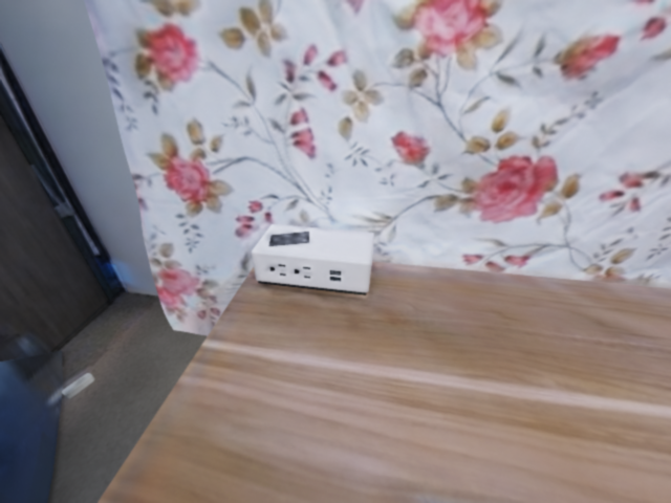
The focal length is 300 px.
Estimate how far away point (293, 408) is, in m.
0.242
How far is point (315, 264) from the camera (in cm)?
33.8
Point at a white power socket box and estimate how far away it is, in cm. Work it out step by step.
Position in the image: (316, 255)
Endpoints: (251, 250), (371, 264)
Span in the image = √((371 - 251)² + (264 - 250)²) = 121 px
True span ≈ 13.9 cm
Distance from the camera = focal length × true span / span in the image = 300 × 13.9 / 121 = 34.5 cm
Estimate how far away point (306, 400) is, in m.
0.247
